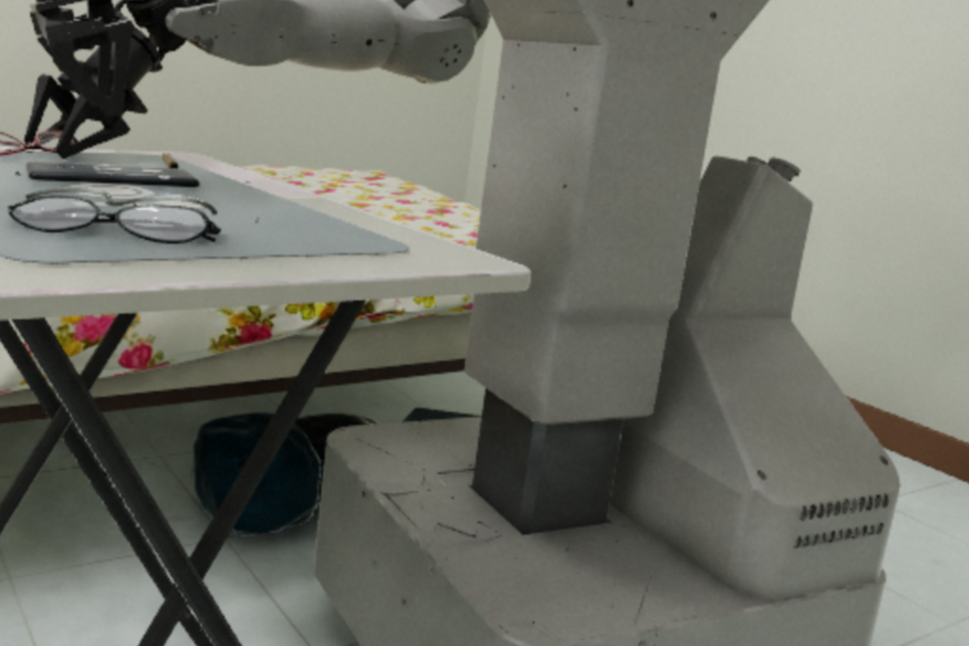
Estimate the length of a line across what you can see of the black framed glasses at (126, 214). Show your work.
Physical size ≈ 13.9 cm
Edge pixels: (12, 205), (213, 222)
Apparent size = √((213 - 12)² + (222 - 205)²) = 202 px
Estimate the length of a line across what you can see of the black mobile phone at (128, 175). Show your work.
Physical size ≈ 15.1 cm
Edge pixels: (26, 170), (196, 179)
Apparent size = √((196 - 26)² + (179 - 170)²) = 170 px
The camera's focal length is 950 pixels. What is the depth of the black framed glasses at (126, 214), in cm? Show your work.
Depth = focal length × physical size / apparent size = 950 × 13.9 / 202 = 65.4 cm
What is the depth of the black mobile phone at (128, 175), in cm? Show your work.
Depth = focal length × physical size / apparent size = 950 × 15.1 / 170 = 84.4 cm
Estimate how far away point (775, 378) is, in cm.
106.7
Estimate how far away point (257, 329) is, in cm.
128.7
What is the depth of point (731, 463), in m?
0.972
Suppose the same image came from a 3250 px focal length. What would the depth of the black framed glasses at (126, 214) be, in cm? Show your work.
Depth = focal length × physical size / apparent size = 3250 × 13.9 / 202 = 223.6 cm
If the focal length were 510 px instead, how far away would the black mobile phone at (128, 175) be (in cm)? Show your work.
Depth = focal length × physical size / apparent size = 510 × 15.1 / 170 = 45.3 cm
